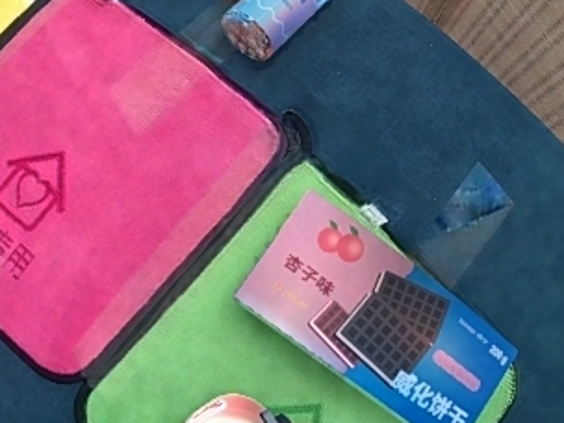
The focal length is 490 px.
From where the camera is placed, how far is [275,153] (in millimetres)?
409

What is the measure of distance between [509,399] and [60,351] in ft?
1.296

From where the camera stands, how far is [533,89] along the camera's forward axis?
2.986 feet

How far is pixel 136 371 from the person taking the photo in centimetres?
36.3

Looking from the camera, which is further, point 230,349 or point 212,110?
point 212,110

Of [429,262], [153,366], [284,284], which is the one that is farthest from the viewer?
[429,262]

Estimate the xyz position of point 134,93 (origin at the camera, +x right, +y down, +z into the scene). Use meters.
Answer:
(-0.127, -0.106, 0.409)

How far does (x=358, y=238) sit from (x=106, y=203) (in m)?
0.205

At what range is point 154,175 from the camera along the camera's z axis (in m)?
0.396

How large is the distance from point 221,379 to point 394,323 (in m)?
0.142

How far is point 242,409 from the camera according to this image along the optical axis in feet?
0.954

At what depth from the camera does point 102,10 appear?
425 mm

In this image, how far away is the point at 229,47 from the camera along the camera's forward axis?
431 mm

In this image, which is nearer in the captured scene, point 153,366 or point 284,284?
point 284,284

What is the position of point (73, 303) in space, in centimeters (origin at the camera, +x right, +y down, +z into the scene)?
(-17.0, 7.3, 36.7)

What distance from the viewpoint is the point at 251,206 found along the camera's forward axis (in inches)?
15.65

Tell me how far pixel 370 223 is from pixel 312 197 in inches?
2.90
